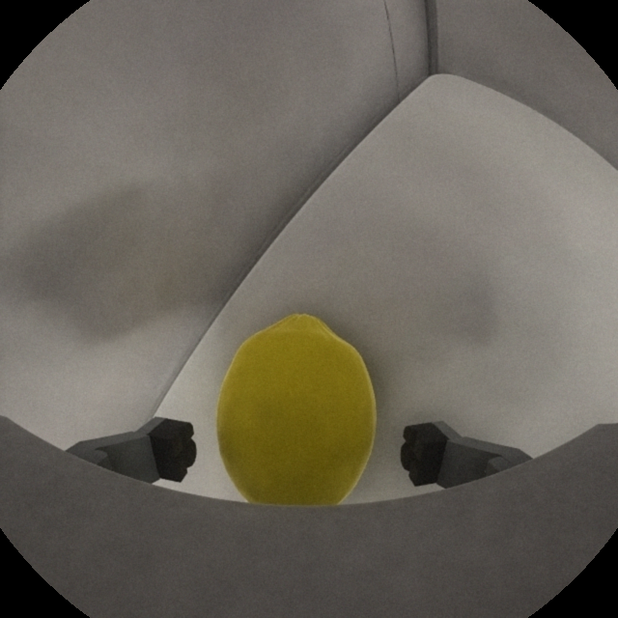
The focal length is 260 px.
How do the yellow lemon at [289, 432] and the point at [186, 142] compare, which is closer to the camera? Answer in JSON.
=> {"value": "yellow lemon at [289, 432]"}
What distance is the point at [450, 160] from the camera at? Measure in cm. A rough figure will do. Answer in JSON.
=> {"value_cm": 14}
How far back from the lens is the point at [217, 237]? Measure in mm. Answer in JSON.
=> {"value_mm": 137}
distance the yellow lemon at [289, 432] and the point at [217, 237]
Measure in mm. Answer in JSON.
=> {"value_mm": 112}
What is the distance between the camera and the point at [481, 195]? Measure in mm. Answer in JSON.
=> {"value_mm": 128}
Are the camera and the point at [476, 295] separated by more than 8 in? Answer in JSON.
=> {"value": false}
